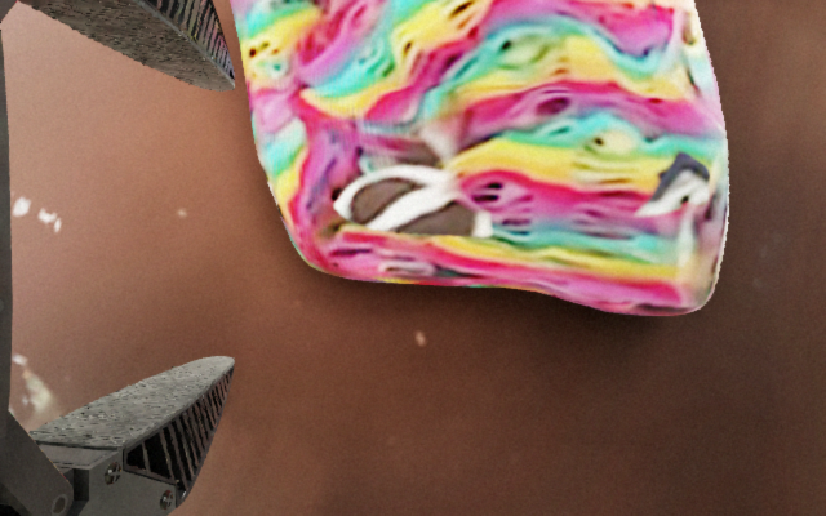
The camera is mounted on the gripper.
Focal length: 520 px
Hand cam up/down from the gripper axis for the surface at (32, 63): up
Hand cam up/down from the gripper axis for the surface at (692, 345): down
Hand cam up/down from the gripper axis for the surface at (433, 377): down
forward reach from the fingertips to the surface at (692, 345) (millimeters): 77
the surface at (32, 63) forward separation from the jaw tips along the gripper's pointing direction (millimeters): 149
